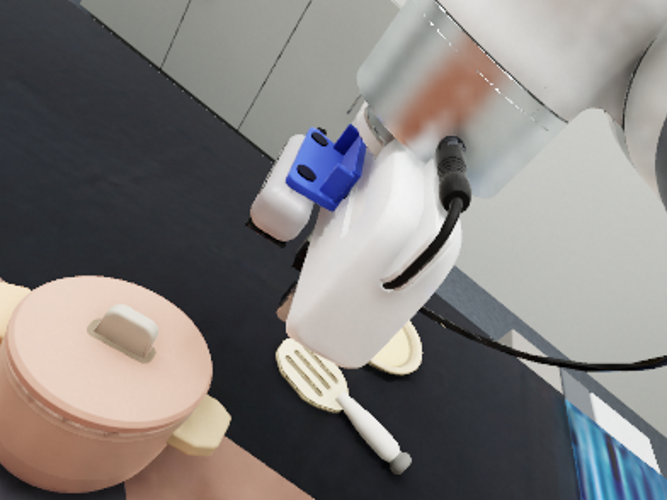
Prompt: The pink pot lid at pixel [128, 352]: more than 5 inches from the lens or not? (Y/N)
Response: Y.

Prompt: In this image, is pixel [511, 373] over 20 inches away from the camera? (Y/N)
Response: Y.

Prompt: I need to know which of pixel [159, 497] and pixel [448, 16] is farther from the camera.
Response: Pixel [159, 497].

